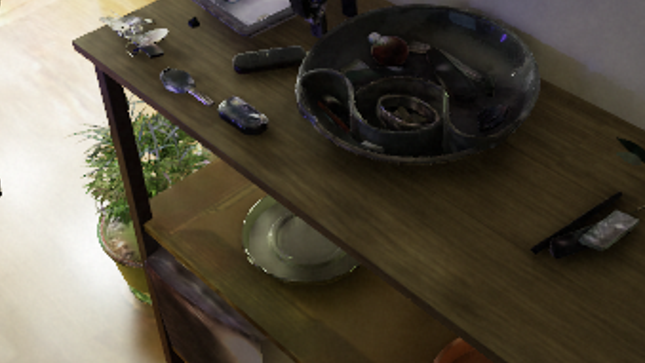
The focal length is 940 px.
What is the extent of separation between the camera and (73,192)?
2.132 m

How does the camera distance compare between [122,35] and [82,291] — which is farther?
[82,291]

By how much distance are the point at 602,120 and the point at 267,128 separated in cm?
38.4

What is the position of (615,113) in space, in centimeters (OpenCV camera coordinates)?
(33.7, -7.9, 107.1)

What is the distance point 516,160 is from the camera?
1024 mm

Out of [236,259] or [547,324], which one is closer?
[547,324]

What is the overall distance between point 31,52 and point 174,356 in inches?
48.07

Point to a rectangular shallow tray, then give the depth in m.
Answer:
(273, 0), 1.278 m

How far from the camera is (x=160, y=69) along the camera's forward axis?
3.867ft

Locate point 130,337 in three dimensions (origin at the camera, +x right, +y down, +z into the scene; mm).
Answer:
(-368, 298, 1827)

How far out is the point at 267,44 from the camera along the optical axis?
3.965 ft

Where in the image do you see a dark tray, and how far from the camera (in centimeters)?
(444, 29), 116.3 centimeters

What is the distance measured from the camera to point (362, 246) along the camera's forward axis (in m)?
0.942

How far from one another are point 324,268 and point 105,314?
2.224 feet

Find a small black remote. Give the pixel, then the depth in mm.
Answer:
[286,56], 1163 mm

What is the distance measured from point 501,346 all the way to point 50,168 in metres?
1.579

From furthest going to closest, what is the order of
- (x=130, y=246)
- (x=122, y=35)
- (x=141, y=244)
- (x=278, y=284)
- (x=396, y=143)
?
(x=130, y=246)
(x=141, y=244)
(x=278, y=284)
(x=122, y=35)
(x=396, y=143)

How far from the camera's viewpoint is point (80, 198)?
2118 millimetres

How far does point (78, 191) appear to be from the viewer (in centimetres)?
213.6

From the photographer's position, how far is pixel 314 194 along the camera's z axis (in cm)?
99.9
